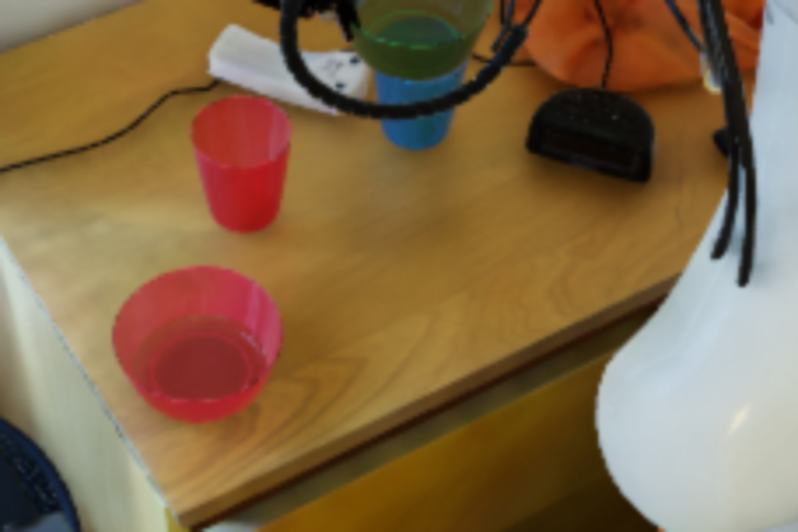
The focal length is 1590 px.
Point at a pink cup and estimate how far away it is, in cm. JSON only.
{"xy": [232, 180], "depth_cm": 116.6}
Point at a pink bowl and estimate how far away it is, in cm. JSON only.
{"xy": [215, 337], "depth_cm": 116.3}
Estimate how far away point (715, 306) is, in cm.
65.6
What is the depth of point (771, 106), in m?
0.615
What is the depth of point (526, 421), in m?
1.226
